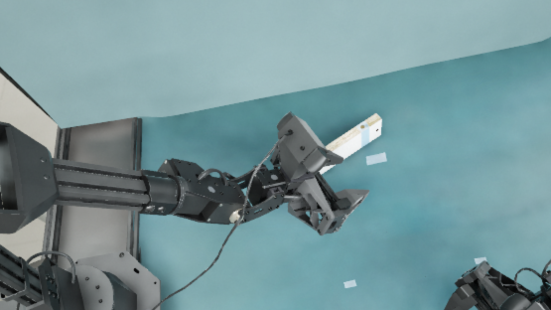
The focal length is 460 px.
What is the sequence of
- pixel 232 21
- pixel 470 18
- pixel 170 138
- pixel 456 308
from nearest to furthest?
pixel 456 308, pixel 232 21, pixel 470 18, pixel 170 138

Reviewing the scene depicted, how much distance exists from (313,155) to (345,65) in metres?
0.36

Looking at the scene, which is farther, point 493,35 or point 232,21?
point 493,35

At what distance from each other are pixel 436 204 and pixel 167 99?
0.53m

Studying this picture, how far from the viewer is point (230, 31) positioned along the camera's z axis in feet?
2.52

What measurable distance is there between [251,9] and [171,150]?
31.8 centimetres

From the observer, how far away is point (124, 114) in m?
0.91

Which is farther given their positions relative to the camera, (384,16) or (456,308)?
(384,16)

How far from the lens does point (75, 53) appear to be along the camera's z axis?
0.77 metres

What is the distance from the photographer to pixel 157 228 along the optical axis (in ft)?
2.66

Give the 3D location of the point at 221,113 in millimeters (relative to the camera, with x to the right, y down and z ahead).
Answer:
(-107, -82, 908)

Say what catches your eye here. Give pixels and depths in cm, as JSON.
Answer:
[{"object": "wooden board", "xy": [353, 138], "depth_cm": 77.5}]

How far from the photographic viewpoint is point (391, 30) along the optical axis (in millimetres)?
806

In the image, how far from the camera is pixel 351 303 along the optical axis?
0.70 meters

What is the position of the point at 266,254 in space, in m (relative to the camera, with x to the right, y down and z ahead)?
(-0.015, 0.165, 0.756)

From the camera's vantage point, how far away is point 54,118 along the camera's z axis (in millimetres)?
907

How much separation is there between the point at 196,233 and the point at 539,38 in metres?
0.72

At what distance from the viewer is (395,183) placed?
0.78 m
